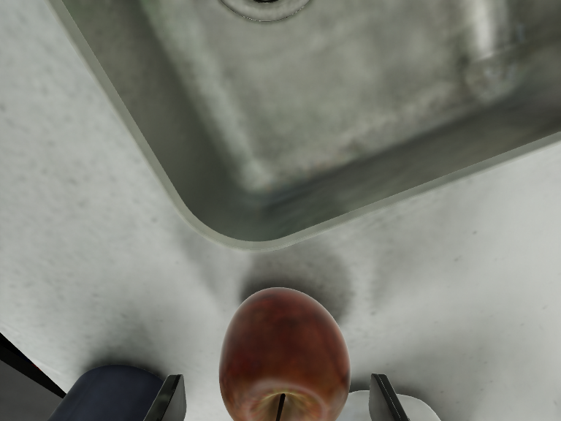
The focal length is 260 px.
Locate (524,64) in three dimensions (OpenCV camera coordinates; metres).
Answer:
(0.206, -0.123, 0.220)

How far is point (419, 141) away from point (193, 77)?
20.9 centimetres

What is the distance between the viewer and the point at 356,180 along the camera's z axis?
21.0cm

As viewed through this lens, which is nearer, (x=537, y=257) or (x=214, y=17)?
(x=537, y=257)

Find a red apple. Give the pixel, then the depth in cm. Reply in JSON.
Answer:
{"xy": [272, 371], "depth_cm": 10.4}

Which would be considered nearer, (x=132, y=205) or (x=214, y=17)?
(x=132, y=205)

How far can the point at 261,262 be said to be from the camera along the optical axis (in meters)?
0.147

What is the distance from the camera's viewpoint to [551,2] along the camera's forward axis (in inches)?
7.48

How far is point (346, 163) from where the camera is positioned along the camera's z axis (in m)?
0.254

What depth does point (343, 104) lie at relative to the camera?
0.846 ft

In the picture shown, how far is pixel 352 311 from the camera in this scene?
0.160m

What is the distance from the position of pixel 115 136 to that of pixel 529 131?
236 millimetres

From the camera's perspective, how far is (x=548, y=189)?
5.15 inches

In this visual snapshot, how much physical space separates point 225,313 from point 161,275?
1.77 inches

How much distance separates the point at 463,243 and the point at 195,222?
5.78 inches

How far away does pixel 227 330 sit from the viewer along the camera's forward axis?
128mm

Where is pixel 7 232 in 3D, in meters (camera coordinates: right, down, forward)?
(-0.147, 0.012, 0.141)
